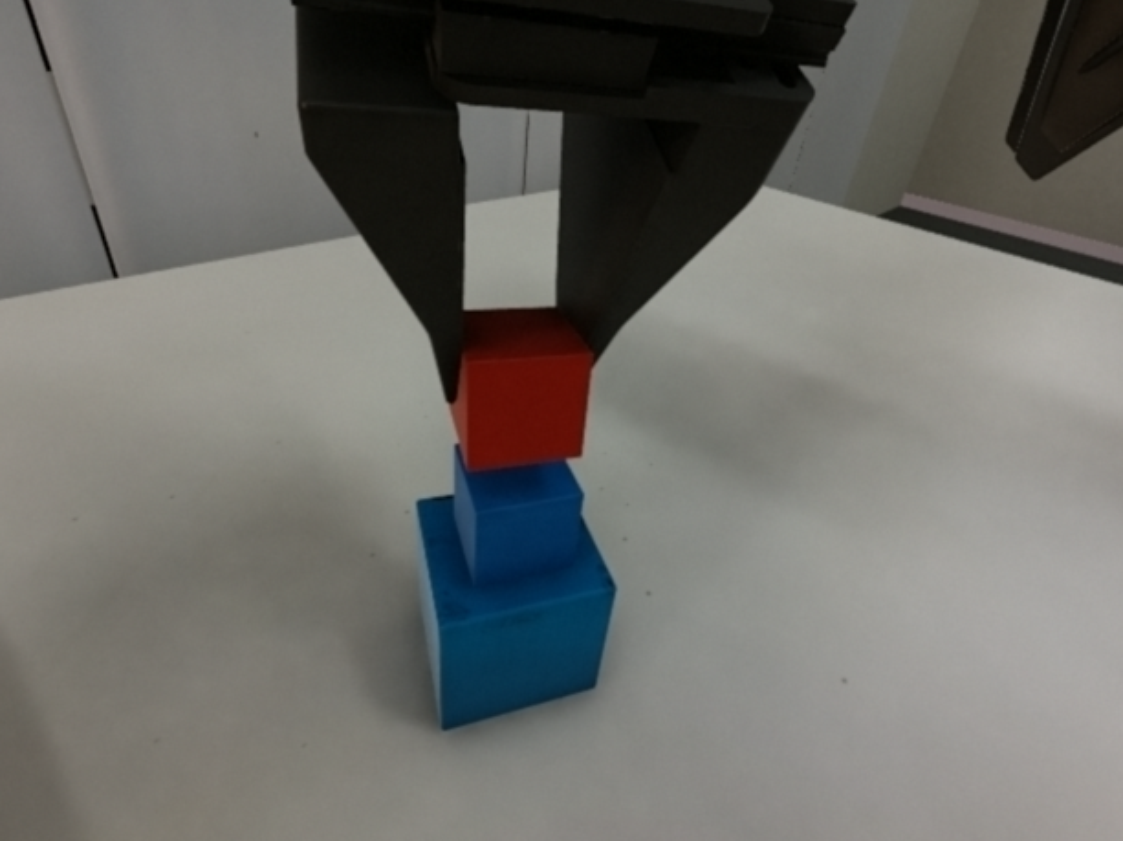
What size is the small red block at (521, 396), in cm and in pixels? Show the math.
Real size ≈ 4.0 cm
Edges: (518, 308), (524, 465)
Apparent size = √((524 − 518)² + (465 − 308)²) = 157 px
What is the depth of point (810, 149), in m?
1.286
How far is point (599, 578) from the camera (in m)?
0.174
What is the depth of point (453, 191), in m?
0.094
